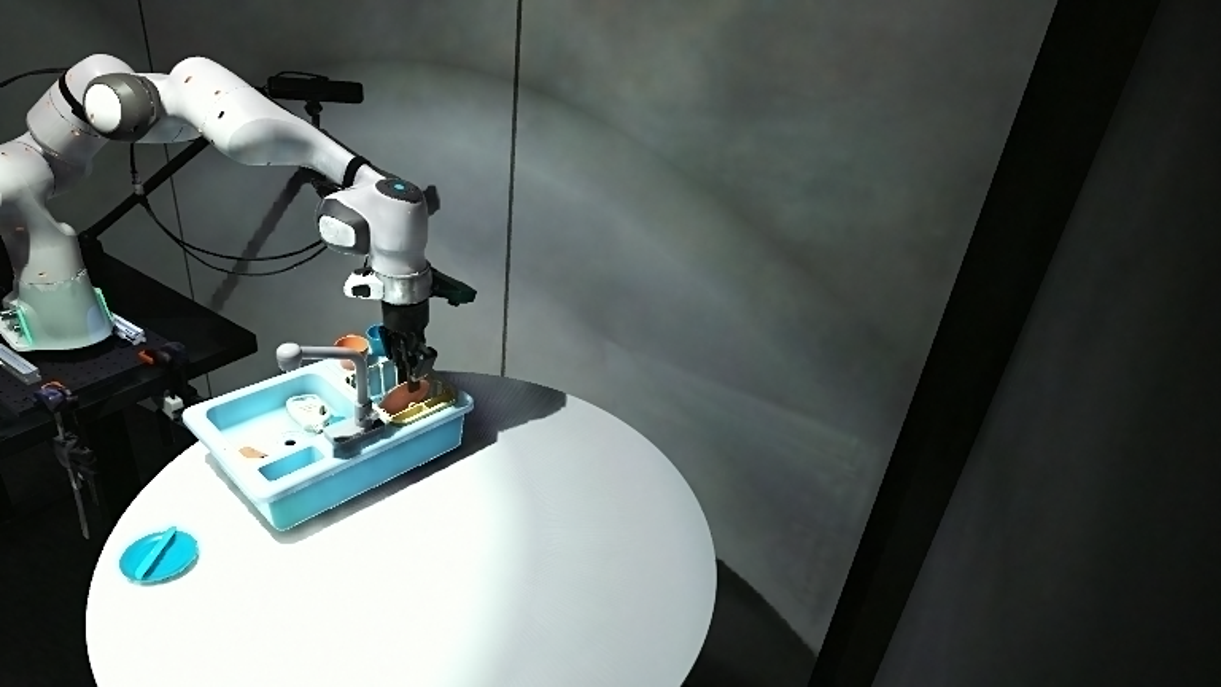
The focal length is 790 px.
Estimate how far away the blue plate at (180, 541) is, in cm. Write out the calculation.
Physical size ~ 8.1 cm
Edge pixels: (160, 580), (191, 535)
Apparent size = sqrt((191 - 160)**2 + (580 - 535)**2) = 55 px
Depth = focal length * physical size / apparent size = 790 * 8.1 / 55 = 116.3 cm
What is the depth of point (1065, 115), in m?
1.312
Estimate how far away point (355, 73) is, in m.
1.893
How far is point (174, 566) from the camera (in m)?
1.109
